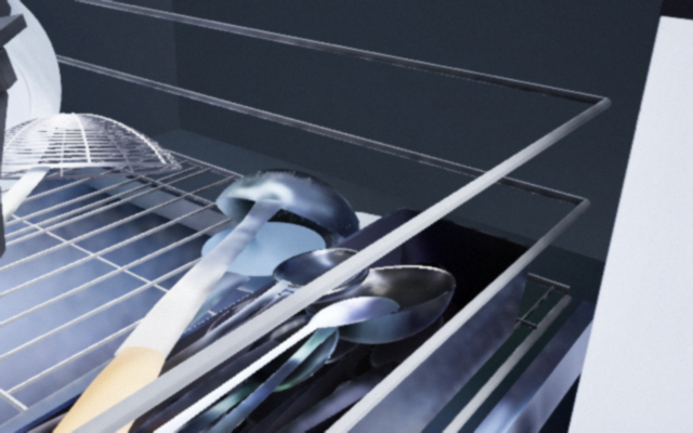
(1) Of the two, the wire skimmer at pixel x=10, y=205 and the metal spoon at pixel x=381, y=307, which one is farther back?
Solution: the wire skimmer
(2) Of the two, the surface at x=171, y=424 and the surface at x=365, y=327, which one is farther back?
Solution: the surface at x=365, y=327
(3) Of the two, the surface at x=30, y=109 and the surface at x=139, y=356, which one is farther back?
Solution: the surface at x=30, y=109
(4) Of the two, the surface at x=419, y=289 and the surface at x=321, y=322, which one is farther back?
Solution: the surface at x=419, y=289
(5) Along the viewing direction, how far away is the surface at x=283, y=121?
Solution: The depth is 57cm.
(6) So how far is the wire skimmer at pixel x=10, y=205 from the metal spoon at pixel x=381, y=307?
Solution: Roughly 21cm in a straight line.
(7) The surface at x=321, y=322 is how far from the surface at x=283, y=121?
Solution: 30cm
